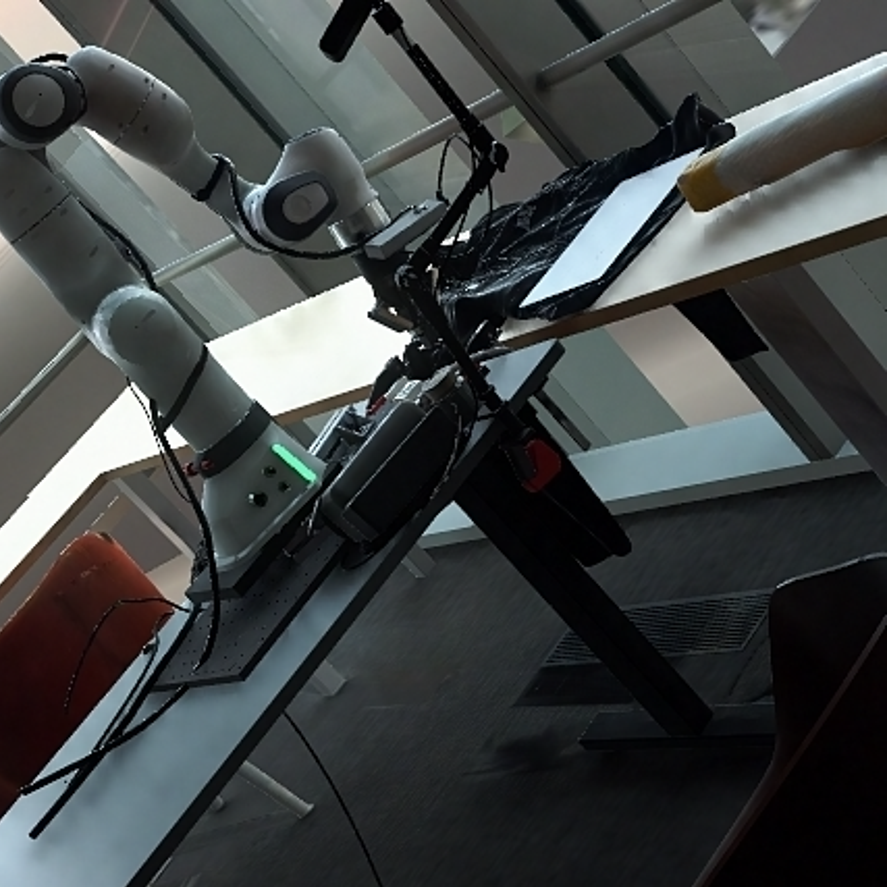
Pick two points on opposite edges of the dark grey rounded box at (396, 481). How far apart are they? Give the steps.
Physical size ~ 11.2 cm
Edges: (359, 450), (423, 504)
Apparent size = sqrt((423 - 359)**2 + (504 - 450)**2) = 84 px
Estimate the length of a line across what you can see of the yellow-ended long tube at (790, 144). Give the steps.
Physical size ~ 7.6 cm
Edges: (777, 116), (802, 168)
Apparent size = sqrt((802 - 777)**2 + (168 - 116)**2) = 58 px
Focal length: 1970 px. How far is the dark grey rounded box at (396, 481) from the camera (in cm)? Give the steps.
Distance from the camera = focal length * physical size / apparent size = 1970 * 11.2 / 84 = 262.7 cm
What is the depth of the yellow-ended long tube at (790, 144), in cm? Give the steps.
Distance from the camera = focal length * physical size / apparent size = 1970 * 7.6 / 58 = 258.1 cm
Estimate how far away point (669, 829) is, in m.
3.073
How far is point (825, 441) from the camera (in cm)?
353.5
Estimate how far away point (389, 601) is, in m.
4.734
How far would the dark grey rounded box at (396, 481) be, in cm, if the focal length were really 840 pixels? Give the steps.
Distance from the camera = focal length * physical size / apparent size = 840 * 11.2 / 84 = 112.0 cm
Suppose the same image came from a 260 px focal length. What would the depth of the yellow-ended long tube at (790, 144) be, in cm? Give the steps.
Distance from the camera = focal length * physical size / apparent size = 260 * 7.6 / 58 = 34.1 cm
